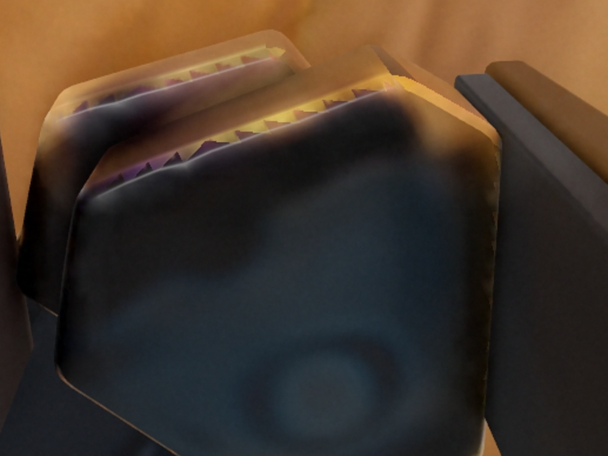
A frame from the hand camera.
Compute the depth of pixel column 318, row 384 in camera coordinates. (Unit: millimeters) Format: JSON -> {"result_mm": 81}
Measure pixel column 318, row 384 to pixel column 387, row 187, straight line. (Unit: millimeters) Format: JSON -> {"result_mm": 20}
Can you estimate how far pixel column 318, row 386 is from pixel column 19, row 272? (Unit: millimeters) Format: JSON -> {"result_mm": 33}
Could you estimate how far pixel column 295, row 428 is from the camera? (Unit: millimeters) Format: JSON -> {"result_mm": 83}
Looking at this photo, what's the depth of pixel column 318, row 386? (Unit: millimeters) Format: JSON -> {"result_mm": 81}
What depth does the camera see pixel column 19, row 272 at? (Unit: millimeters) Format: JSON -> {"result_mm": 90}
